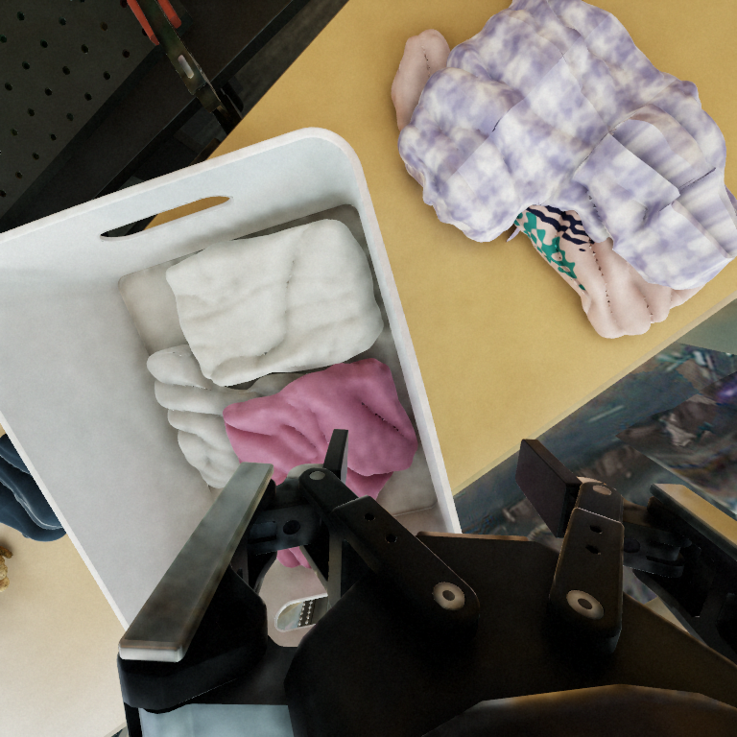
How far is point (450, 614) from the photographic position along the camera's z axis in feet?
0.206

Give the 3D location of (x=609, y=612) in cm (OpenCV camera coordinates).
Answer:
(4.5, 4.5, 6.5)

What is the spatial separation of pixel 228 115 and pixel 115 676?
30.53 inches

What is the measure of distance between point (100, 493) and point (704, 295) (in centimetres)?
60.6

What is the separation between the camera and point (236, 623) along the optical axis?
69 mm

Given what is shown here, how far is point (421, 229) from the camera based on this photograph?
35.2 centimetres

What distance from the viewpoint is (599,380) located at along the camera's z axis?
38.5 cm

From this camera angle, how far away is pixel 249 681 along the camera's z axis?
0.203 ft

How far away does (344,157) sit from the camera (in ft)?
0.673

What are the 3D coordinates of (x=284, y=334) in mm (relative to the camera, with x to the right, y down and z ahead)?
(-78, -32, 324)

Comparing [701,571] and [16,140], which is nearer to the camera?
[701,571]

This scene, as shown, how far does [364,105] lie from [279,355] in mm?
248

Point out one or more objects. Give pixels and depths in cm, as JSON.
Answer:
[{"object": "white cloth", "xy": [309, 296], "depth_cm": 30.1}, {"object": "purple checkered cloth", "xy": [542, 98], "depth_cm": 26.6}]

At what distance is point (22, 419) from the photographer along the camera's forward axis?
254 mm

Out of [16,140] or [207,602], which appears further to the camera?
[16,140]

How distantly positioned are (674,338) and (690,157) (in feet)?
0.659

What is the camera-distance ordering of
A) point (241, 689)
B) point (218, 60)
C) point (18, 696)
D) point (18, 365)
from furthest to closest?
point (18, 696) → point (218, 60) → point (18, 365) → point (241, 689)

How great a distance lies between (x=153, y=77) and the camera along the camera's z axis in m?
0.315
